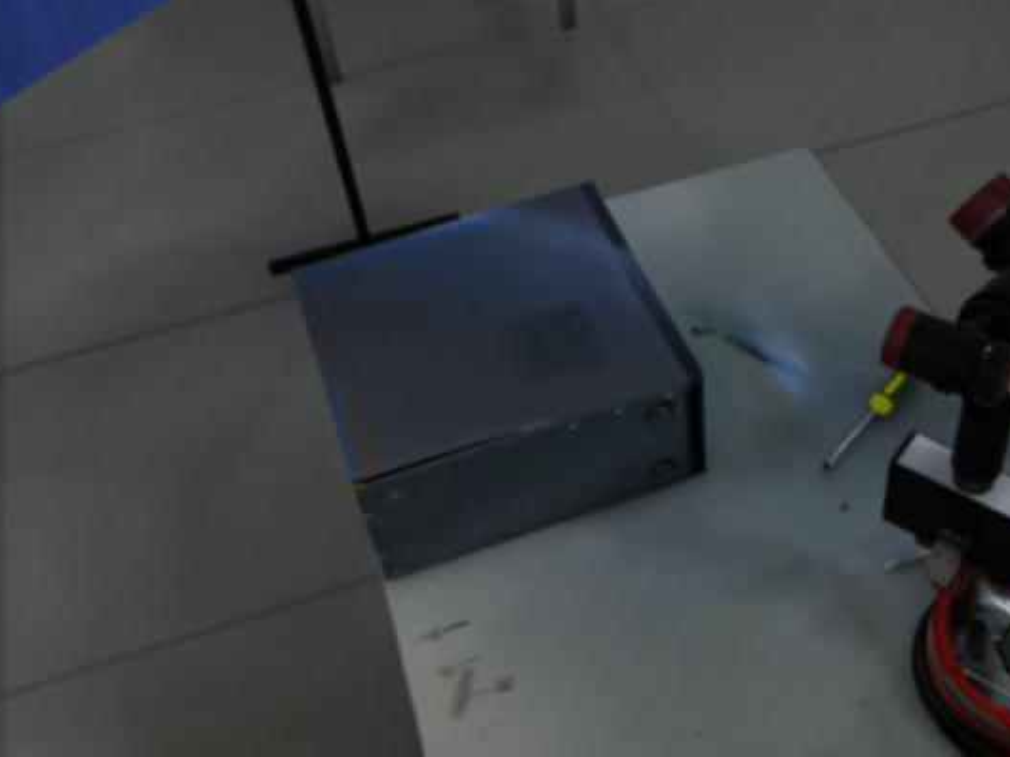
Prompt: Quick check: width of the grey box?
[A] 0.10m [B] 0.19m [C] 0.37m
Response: C

